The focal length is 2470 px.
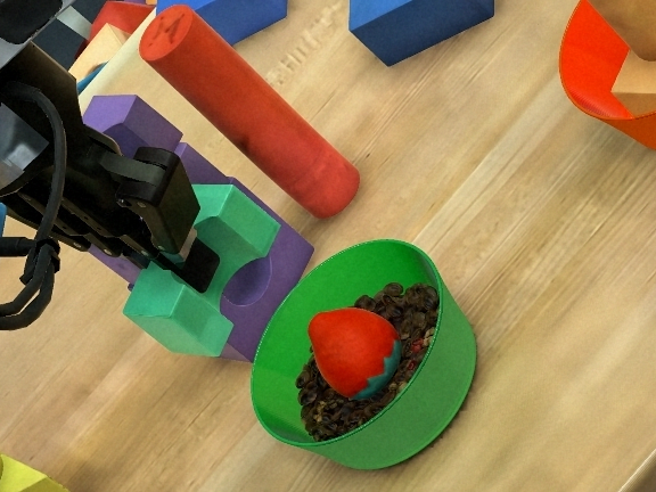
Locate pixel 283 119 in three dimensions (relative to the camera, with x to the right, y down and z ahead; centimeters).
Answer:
(-2.4, -6.9, 134.2)

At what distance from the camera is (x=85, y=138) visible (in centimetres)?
112.6

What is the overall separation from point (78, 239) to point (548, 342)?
0.238 m

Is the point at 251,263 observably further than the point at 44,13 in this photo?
Yes

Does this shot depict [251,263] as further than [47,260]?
Yes

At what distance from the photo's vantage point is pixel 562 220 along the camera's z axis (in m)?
1.269

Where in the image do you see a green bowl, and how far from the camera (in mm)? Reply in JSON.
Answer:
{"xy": [453, 378], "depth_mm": 1226}

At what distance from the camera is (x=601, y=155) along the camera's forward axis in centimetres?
127.7

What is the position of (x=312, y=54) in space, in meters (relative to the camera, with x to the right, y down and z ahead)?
(-0.009, -0.115, 1.482)

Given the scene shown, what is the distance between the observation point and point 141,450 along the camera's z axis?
1.380 metres

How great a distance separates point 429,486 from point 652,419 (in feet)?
0.417

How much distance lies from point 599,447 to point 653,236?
0.118m

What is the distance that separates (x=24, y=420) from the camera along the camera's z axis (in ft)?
4.800

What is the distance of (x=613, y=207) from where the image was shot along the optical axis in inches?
49.25

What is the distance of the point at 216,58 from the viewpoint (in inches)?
51.44

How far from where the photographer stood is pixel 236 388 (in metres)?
1.358

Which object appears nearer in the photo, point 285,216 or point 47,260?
point 47,260

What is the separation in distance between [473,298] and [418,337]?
0.042 meters

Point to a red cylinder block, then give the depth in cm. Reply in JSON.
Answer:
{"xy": [228, 88], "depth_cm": 131.5}

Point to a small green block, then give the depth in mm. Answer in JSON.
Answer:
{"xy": [206, 335], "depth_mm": 1194}
